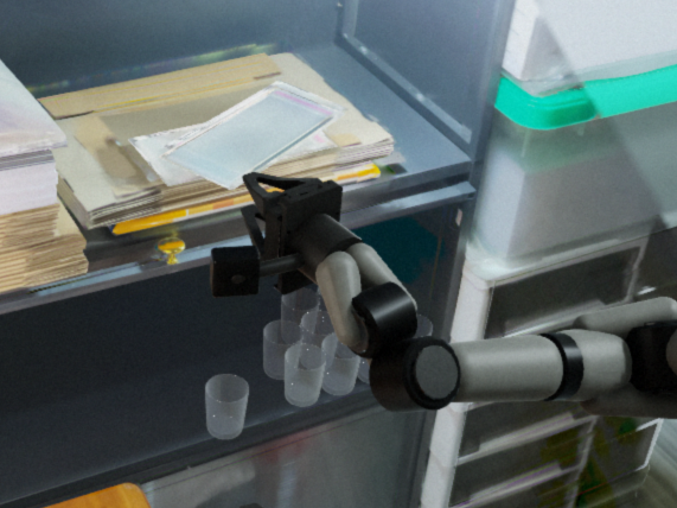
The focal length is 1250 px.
point (55,272) z distance from camera (m) = 1.18
lens-to-point (493,298) distance (m) = 1.55
farther from viewpoint point (66,194) vs point (349,482) = point (349,482)
lens-to-glass @ (232,412) distance (m) = 1.45
measured depth of the packet @ (210,150) (m) = 1.28
point (372,417) distance from lens (m) = 1.62
closer to camera (point (453,497) vs point (387,340)) = point (387,340)
